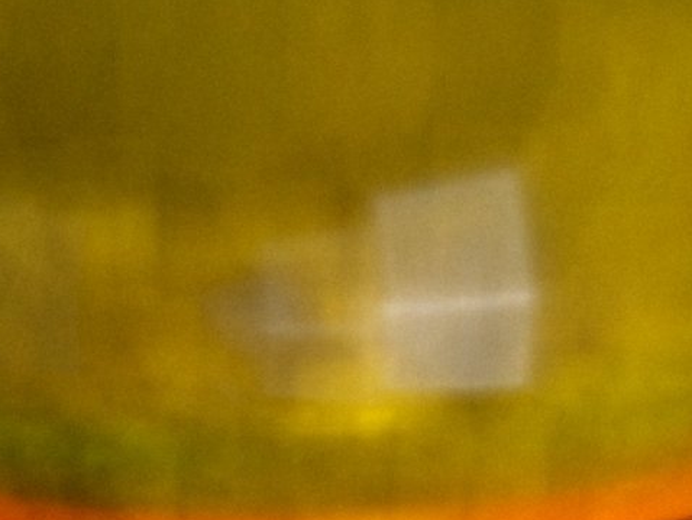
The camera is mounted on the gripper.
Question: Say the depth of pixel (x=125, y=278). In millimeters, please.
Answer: 46 mm

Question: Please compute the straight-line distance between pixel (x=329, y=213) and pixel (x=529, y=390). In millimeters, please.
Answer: 8 mm

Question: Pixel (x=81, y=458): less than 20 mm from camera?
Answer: no

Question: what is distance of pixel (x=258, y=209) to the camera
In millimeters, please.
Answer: 46 mm

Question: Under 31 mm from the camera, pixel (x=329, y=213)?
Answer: no

